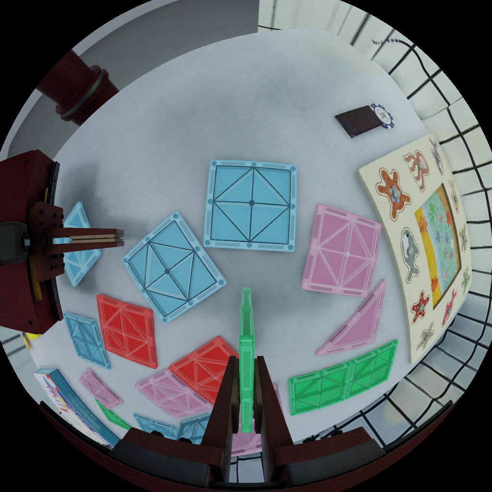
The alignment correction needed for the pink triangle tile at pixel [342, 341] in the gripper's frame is 9.7 cm right and 1.7 cm down.
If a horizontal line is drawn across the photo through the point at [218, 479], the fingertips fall above it.
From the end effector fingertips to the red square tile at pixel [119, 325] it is 14.7 cm.
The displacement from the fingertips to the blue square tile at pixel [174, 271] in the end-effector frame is 6.1 cm left, 5.7 cm up and 5.2 cm forward.
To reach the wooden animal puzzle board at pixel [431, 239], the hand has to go right.
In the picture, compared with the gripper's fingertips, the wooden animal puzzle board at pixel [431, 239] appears higher.
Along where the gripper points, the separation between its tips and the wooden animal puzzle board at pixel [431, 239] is 5.1 cm.
